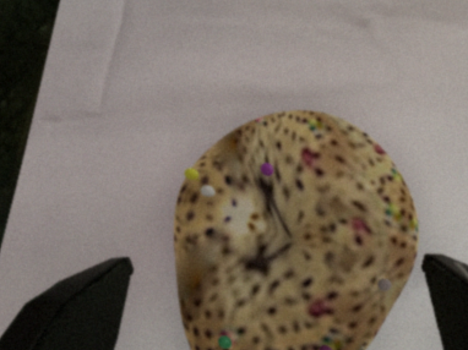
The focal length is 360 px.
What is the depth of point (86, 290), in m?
0.08
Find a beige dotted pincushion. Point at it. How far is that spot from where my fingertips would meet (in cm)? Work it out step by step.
Where the fingertips would meet: at (279, 264), depth ≈ 10.3 cm
Beige dotted pincushion: at (251, 252), depth ≈ 10.6 cm
Ahead = object depth - fingertip depth = 10.6 - 10.3 = 0.3 cm
Right of the fingertips ≈ -0.8 cm
Down from the fingertips ≈ -0.3 cm
Straight-line distance = √(ahead² + right² + down²) = √(0.3² + (-0.8)² + (-0.3)²) = 0.9 cm
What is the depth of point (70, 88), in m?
0.15
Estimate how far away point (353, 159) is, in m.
0.11
